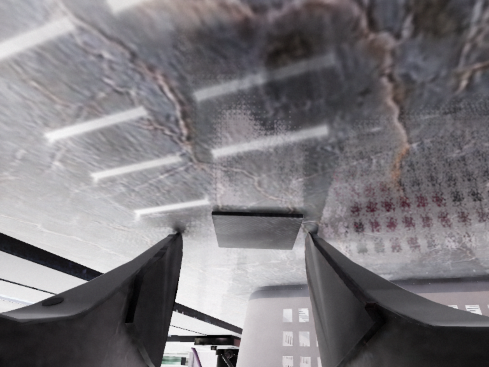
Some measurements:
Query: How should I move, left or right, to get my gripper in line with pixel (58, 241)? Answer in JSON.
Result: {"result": "left"}
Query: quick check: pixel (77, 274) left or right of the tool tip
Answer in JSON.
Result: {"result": "left"}
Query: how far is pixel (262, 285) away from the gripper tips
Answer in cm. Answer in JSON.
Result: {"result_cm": 10.1}
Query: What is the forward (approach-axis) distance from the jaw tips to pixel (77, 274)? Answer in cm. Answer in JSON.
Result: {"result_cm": 2.6}
